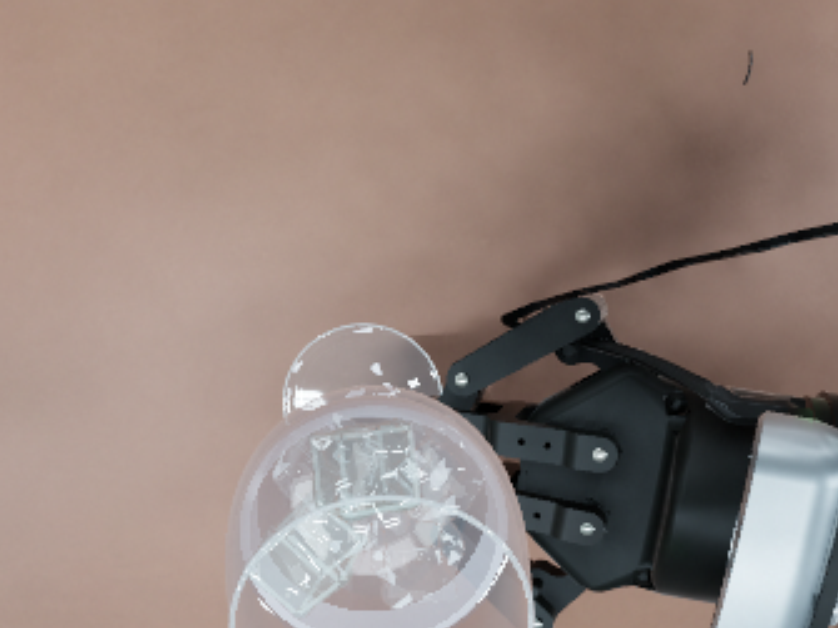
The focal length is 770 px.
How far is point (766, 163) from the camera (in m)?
0.322
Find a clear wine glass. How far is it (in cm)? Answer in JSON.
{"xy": [444, 564], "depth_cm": 20.1}
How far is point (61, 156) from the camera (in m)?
0.324
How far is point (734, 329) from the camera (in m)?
0.336
